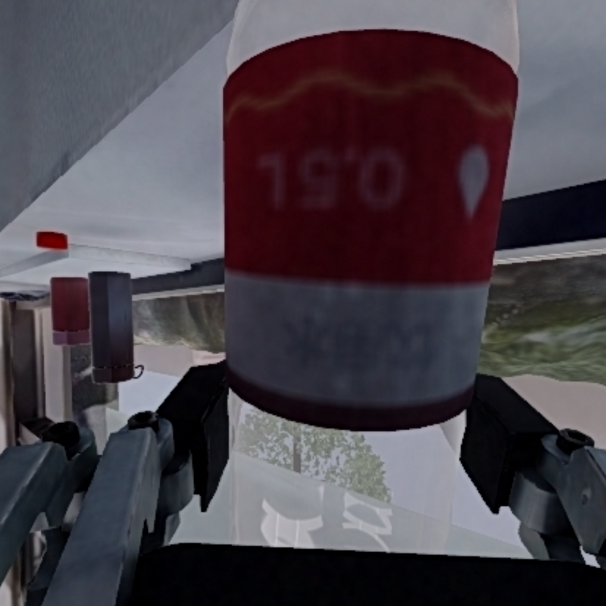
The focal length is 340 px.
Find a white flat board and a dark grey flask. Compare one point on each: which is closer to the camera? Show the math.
White flat board: pixel (144, 263), depth ≈ 54.5 cm
Dark grey flask: pixel (118, 330), depth ≈ 61.3 cm
Comparison: 54.5 < 61.3
Closer to the camera: white flat board
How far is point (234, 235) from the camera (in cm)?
6.8
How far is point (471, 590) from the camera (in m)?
0.038
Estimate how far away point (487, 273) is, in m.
0.067
